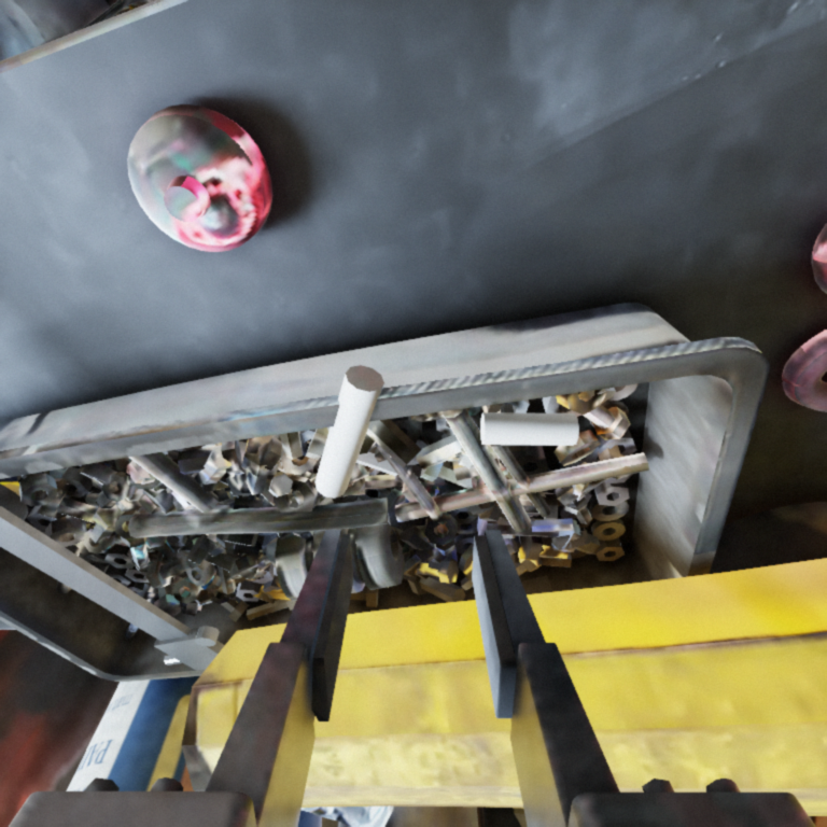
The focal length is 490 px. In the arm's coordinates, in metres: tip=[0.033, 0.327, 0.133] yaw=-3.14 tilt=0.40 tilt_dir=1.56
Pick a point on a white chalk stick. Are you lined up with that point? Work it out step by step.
White chalk stick: at (358, 410)
Spot straight below the gripper: (414, 357)
Offset right in the image: about -0.017 m
Offset up in the image: about 0.015 m, ignoring height (the point only appears below the landing spot because of the viewpoint)
Image right, in the arm's axes = (cos(yaw), sin(yaw)) = (cos(-3.14), sin(-3.14)) = (-1.000, -0.002)
Image up, in the arm's axes = (-sin(yaw), cos(yaw)) = (0.002, -1.000)
Move = offset right * image right + offset up * image up = -0.017 * (-1.000, -0.002) + 0.015 * (0.002, -1.000) = (0.017, -0.015) m
New position = tip + move = (0.033, 0.327) + (0.017, -0.015) = (0.050, 0.312) m
Distance to move = sqrt(0.017^2 + (-0.015)^2) = 0.023 m
Lined up (within 0.02 m)? 0.023 >= 0.02, so no
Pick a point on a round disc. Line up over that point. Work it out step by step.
Round disc: at (215, 185)
Spot straight below the gripper: (414, 357)
Offset right in the image: about -0.058 m
Offset up in the image: about 0.070 m
Image right, in the arm's axes = (cos(yaw), sin(yaw)) = (cos(-3.14), sin(-3.14)) = (-1.000, -0.002)
Image up, in the arm's axes = (-sin(yaw), cos(yaw)) = (0.002, -1.000)
Move = offset right * image right + offset up * image up = -0.058 * (-1.000, -0.002) + 0.070 * (0.002, -1.000) = (0.058, -0.070) m
New position = tip + move = (0.033, 0.327) + (0.058, -0.070) = (0.091, 0.257) m
Distance to move = sqrt(0.058^2 + (-0.070)^2) = 0.091 m
Lined up already (within 0.02 m)? 0.091 >= 0.02, so no
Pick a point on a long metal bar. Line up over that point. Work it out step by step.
Long metal bar: at (277, 523)
Spot straight below the gripper: (414, 357)
Offset right in the image: about -0.065 m
Offset up in the image: about -0.079 m
Image right, in the arm's axes = (cos(yaw), sin(yaw)) = (cos(-3.14), sin(-3.14)) = (-1.000, -0.002)
Image up, in the arm's axes = (-sin(yaw), cos(yaw)) = (0.002, -1.000)
Move = offset right * image right + offset up * image up = -0.065 * (-1.000, -0.002) + (-0.079) * (0.002, -1.000) = (0.065, 0.079) m
New position = tip + move = (0.033, 0.327) + (0.065, 0.079) = (0.098, 0.406) m
Distance to move = sqrt(0.065^2 + 0.079^2) = 0.102 m
Lined up already (within 0.02 m)? 0.102 >= 0.02, so no
